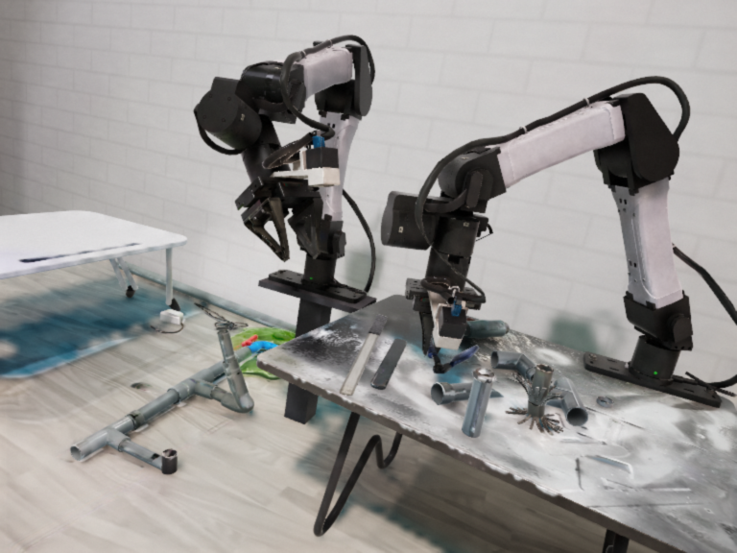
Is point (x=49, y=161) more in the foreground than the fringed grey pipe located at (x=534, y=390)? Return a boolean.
false
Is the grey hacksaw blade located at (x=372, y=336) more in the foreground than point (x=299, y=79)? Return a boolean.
false
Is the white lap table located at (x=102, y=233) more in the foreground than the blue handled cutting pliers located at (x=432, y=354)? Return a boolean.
false
